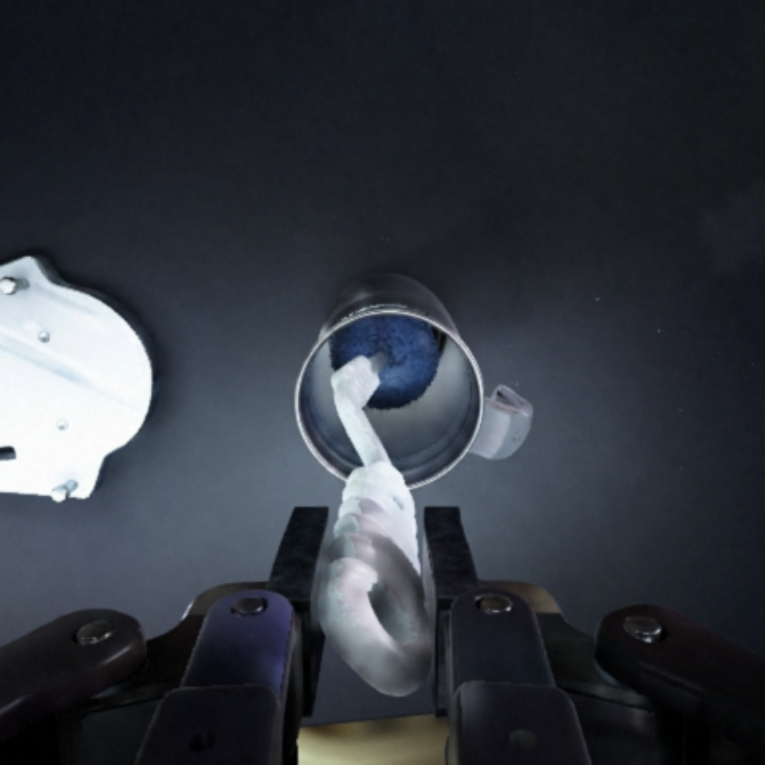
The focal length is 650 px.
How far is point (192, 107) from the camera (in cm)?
47.6
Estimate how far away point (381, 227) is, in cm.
49.4
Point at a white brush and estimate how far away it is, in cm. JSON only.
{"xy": [364, 576], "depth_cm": 10.7}
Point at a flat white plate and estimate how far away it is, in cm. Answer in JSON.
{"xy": [39, 378], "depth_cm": 49.4}
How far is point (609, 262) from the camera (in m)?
0.501
